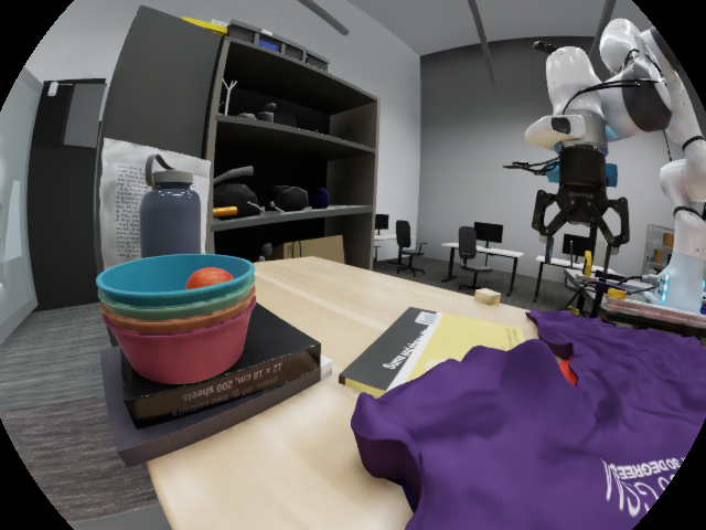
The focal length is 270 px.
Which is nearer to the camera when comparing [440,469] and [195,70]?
[440,469]

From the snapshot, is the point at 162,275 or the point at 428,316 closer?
the point at 162,275

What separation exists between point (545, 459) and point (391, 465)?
0.094m

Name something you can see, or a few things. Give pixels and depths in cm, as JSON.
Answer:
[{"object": "black box", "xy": [275, 345], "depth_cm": 20.8}, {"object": "orange bowl", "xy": [166, 329], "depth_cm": 11.7}, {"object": "teal bowl", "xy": [124, 277], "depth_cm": 15.8}, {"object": "green bowl", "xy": [125, 309], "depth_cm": 10.4}, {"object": "water bottle", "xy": [166, 223], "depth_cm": 25.2}]

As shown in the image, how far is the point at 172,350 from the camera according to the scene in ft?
0.399

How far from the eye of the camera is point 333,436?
0.539 feet

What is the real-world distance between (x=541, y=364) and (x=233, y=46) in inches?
51.92

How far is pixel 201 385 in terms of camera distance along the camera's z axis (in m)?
0.144

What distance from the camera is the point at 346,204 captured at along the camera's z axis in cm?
165.3

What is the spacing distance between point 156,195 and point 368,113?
1.505m

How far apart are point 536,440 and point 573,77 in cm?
41.9

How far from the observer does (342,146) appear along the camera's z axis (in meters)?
1.303

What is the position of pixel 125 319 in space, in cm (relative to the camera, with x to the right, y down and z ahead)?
(-12.6, 3.0, 10.6)

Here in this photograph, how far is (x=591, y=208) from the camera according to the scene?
0.789 feet

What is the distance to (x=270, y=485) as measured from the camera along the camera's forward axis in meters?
0.115

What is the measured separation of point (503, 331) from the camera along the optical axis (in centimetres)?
33.1

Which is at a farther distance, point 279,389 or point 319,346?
point 319,346

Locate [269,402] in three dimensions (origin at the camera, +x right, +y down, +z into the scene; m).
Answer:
(-0.066, 0.109, 0.185)
